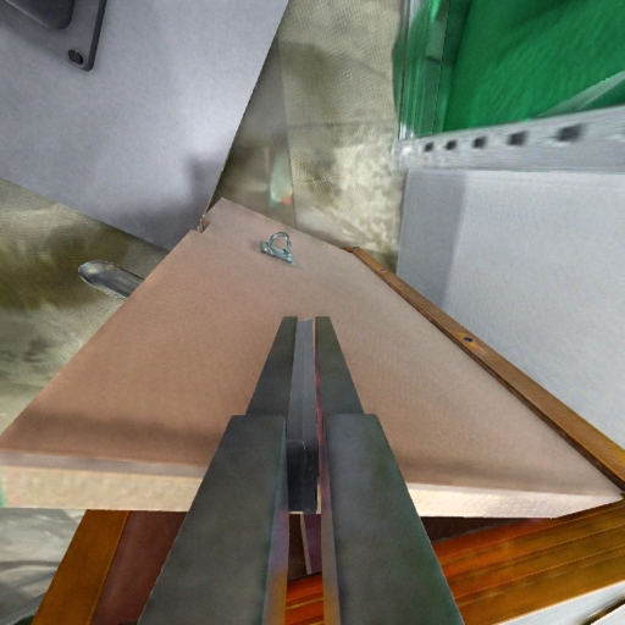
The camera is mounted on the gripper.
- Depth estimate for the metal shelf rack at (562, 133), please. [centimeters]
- Approx. 17.9 centimeters.
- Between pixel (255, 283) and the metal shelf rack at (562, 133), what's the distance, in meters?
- Approx. 0.229 meters.
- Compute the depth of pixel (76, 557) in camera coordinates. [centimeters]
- Approx. 9.5 centimeters.
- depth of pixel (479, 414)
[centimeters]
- Approx. 12.1 centimeters.
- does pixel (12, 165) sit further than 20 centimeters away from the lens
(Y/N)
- Y.
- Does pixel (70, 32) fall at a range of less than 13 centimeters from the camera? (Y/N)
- N.
